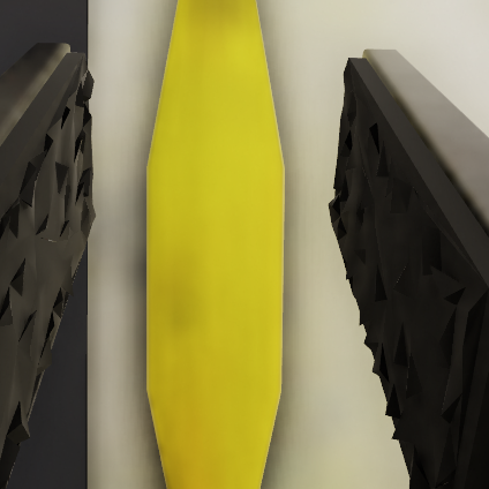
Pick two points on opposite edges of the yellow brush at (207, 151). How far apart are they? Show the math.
Actual size ≈ 2.1 cm
Edges: (150, 151), (281, 151)
Size in pixels = 281 - 150 = 131 px
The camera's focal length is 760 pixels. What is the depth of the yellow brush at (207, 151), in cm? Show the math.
Depth = focal length · actual size / size in pixels = 760 · 2.1 / 131 = 12.2 cm
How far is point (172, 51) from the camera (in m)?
0.130
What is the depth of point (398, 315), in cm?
6.2
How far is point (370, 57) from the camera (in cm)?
8.7
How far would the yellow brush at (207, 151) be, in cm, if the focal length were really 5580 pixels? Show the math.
Depth = focal length · actual size / size in pixels = 5580 · 2.1 / 131 = 89.5 cm
